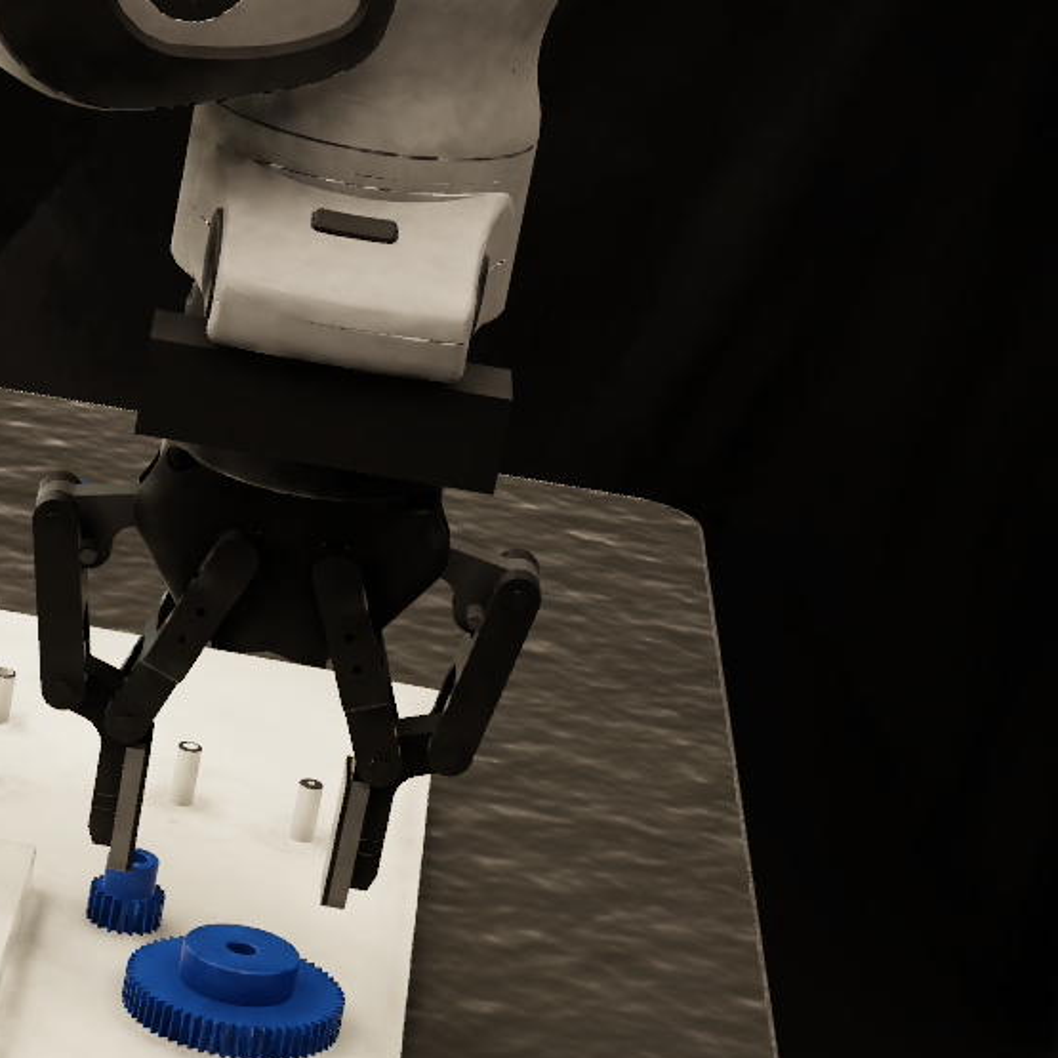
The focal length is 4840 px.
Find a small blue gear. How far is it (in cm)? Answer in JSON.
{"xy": [136, 912], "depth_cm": 138.6}
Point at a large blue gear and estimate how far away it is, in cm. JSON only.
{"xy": [262, 982], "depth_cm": 132.9}
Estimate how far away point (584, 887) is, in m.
1.494
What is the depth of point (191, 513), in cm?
127.1
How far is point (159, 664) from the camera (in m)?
1.281
